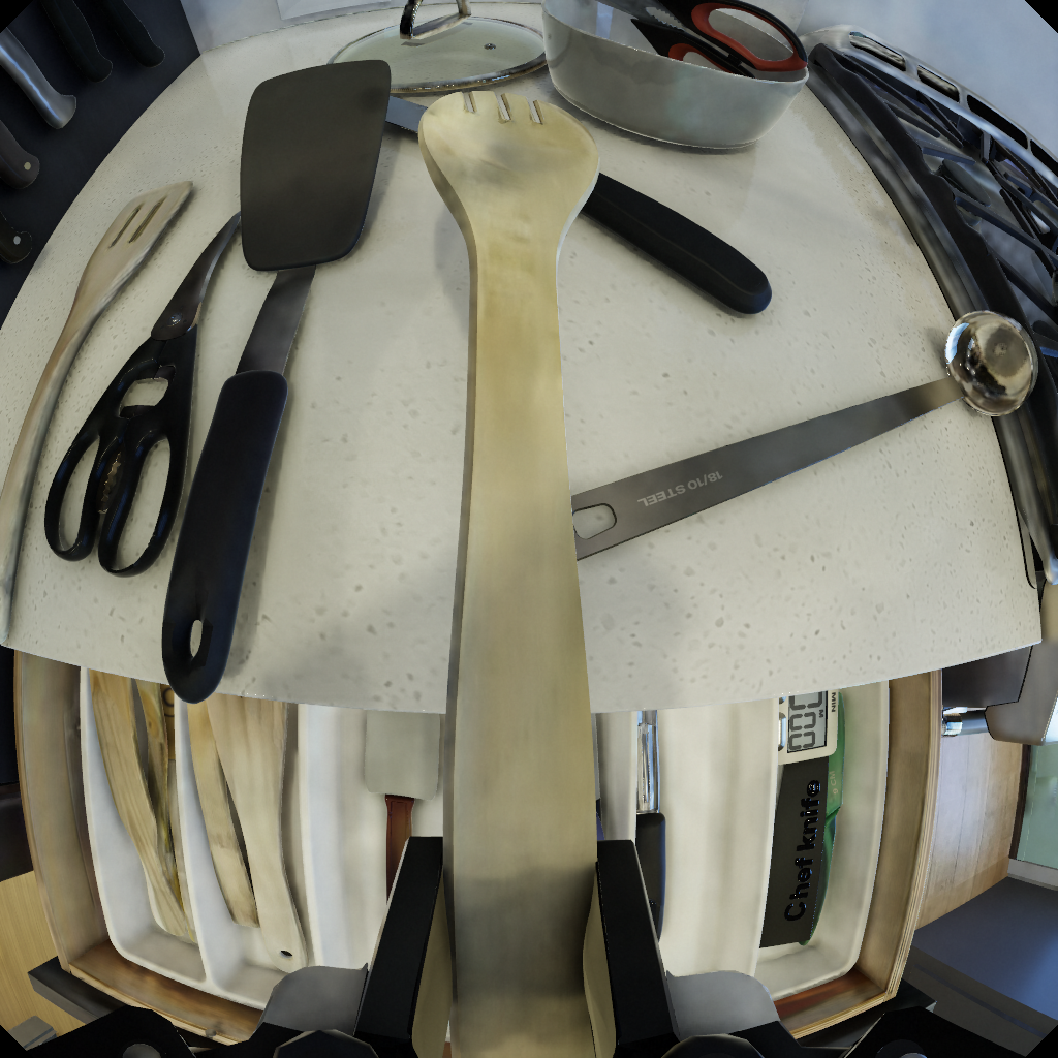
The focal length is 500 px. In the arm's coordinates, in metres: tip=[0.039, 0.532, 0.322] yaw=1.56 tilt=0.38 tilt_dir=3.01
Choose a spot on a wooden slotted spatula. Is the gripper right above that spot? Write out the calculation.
Wooden slotted spatula: pixel (114, 275)
Going straight down, the gripper lands at: (509, 715)
Error right in the image ≈ -0.229 m
Error up in the image ≈ 0.224 m
Image right, in the arm's axes = (cos(yaw), sin(yaw)) = (cos(1.56), sin(1.56)) = (0.011, 1.000)
Image up, in the arm's axes = (-sin(yaw), cos(yaw)) = (-1.000, 0.011)
Move = error right · image right + error up · image up = -0.229 · (0.011, 1.000) + 0.224 · (-1.000, 0.011) = (-0.227, -0.227) m
Target = tip + move = (0.039, 0.532) + (-0.227, -0.227) = (-0.188, 0.305) m
Distance to move = √((-0.227)² + (-0.227)²) = 0.321 m
Lined up (within 0.02 m)? 0.321 ≥ 0.02, so no
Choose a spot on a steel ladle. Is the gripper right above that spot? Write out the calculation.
Steel ladle: pixel (987, 351)
Going straight down, the gripper lands at: (509, 715)
Error right in the image ≈ 0.267 m
Error up in the image ≈ 0.185 m
Image right, in the arm's axes = (cos(yaw), sin(yaw)) = (cos(1.56), sin(1.56)) = (0.011, 1.000)
Image up, in the arm's axes = (-sin(yaw), cos(yaw)) = (-1.000, 0.011)
Move = error right · image right + error up · image up = 0.267 · (0.011, 1.000) + 0.185 · (-1.000, 0.011) = (-0.182, 0.269) m
Target = tip + move = (0.039, 0.532) + (-0.182, 0.269) = (-0.143, 0.801) m
Distance to move = √((-0.182)² + 0.269²) = 0.325 m
Lined up (within 0.02 m)? 0.325 ≥ 0.02, so no
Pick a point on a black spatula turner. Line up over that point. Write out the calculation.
Black spatula turner: pixel (327, 132)
Going straight down, the gripper lands at: (509, 715)
Error right in the image ≈ -0.096 m
Error up in the image ≈ 0.269 m
Image right, in the arm's axes = (cos(yaw), sin(yaw)) = (cos(1.56), sin(1.56)) = (0.011, 1.000)
Image up, in the arm's axes = (-sin(yaw), cos(yaw)) = (-1.000, 0.011)
Move = error right · image right + error up · image up = -0.096 · (0.011, 1.000) + 0.269 · (-1.000, 0.011) = (-0.270, -0.093) m
Target = tip + move = (0.039, 0.532) + (-0.270, -0.093) = (-0.231, 0.439) m
Distance to move = √((-0.270)² + (-0.093)²) = 0.286 m
Lined up before moving (within 0.02 m)? 0.286 ≥ 0.02, so no
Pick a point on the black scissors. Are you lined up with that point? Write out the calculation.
Black scissors: pixel (141, 424)
Going straight down, the gripper lands at: (509, 715)
Error right in the image ≈ -0.161 m
Error up in the image ≈ 0.123 m
Image right, in the arm's axes = (cos(yaw), sin(yaw)) = (cos(1.56), sin(1.56)) = (0.011, 1.000)
Image up, in the arm's axes = (-sin(yaw), cos(yaw)) = (-1.000, 0.011)
Move = error right · image right + error up · image up = -0.161 · (0.011, 1.000) + 0.123 · (-1.000, 0.011) = (-0.125, -0.160) m
Target = tip + move = (0.039, 0.532) + (-0.125, -0.160) = (-0.086, 0.372) m
Distance to move = √((-0.125)² + (-0.160)²) = 0.203 m
Lined up (within 0.02 m)? 0.203 ≥ 0.02, so no
